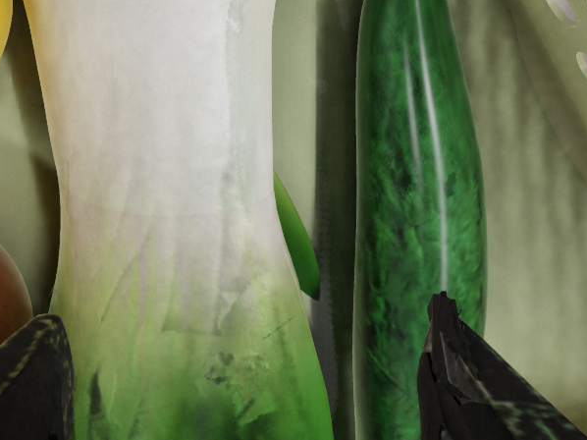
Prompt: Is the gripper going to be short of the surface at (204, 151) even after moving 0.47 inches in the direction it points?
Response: yes

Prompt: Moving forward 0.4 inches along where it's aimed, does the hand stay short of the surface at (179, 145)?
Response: yes

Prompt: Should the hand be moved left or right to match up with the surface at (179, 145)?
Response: left

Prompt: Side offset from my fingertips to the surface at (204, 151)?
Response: 0.3 inches to the left

